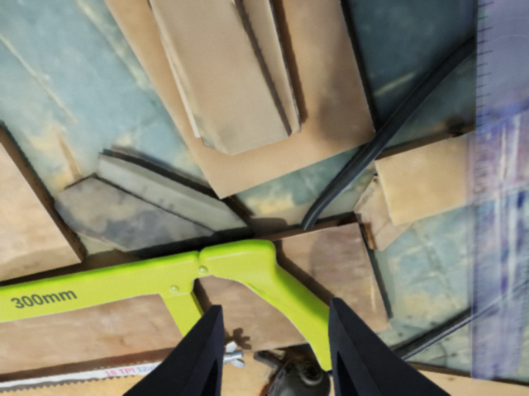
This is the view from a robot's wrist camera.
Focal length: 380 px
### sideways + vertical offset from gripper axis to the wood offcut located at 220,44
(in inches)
Left by 0.9 inches, then up by 2.8 inches

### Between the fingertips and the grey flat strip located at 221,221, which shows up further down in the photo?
The fingertips

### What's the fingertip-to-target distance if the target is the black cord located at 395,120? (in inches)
4.6 inches

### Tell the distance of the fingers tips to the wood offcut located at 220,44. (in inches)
4.3 inches

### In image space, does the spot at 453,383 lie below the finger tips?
Yes

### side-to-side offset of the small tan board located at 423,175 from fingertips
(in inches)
Right by 3.2 inches

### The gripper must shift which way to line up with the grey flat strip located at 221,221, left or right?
Left

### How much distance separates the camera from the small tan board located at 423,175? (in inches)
8.0 inches

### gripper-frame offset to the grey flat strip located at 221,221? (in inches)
Left by 1.2 inches, then down by 1.3 inches, then forward by 4.4 inches

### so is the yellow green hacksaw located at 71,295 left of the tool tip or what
Yes

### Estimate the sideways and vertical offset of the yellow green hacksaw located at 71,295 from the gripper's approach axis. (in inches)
Left by 5.0 inches, then down by 3.2 inches

